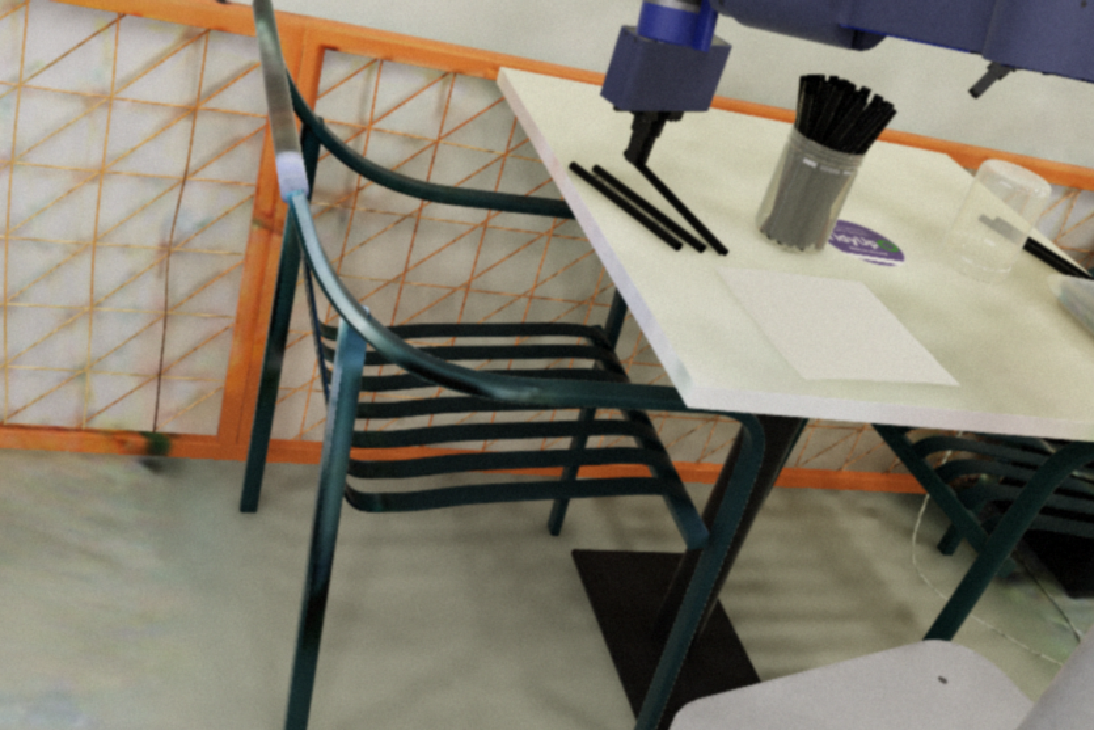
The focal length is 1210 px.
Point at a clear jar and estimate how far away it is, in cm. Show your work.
Position in the image: (985, 243)
Edge pixels: (967, 275), (1021, 167)
Size in the image = √((1021 - 967)² + (275 - 167)²) = 121 px
Physical size ≈ 15.5 cm
Distance from the camera = focal length · physical size / size in the image = 1210 · 15.5 / 121 = 155.0 cm
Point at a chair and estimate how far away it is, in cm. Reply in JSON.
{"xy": [1076, 454], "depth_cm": 155.2}
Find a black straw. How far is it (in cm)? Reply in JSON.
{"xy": [640, 163], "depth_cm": 145.7}
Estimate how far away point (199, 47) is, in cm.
163.4
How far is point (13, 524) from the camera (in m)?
1.736
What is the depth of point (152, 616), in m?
1.670
